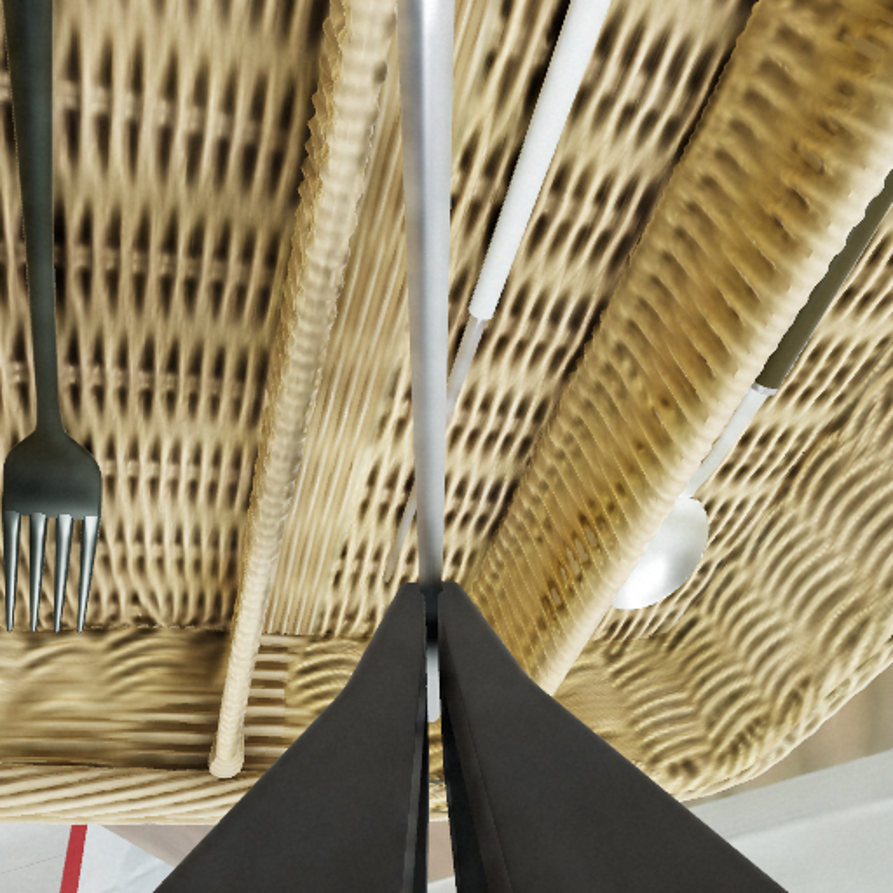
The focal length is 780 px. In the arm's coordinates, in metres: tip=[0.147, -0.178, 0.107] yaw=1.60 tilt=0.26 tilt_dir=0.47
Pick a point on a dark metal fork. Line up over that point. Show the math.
Dark metal fork: at (53, 482)
Spot straight below the gripper: (366, 264)
Offset right in the image ≈ -0.089 m
Offset up in the image ≈ -0.054 m
Image right, in the arm's axes = (cos(yaw), sin(yaw)) = (cos(1.60), sin(1.60)) = (-0.029, 1.000)
Image up, in the arm's axes = (-sin(yaw), cos(yaw)) = (-1.000, -0.029)
Move = offset right × image right + offset up × image up = -0.089 × (-0.029, 1.000) + (-0.054) × (-1.000, -0.029) = (0.057, -0.087) m
Goal = tip + move = (0.147, -0.178) + (0.057, -0.087) = (0.204, -0.265) m
Length of the move = √(0.057² + (-0.087)²) = 0.104 m
Lined up before the move (within 0.02 m)? 0.104 ≥ 0.02, so no
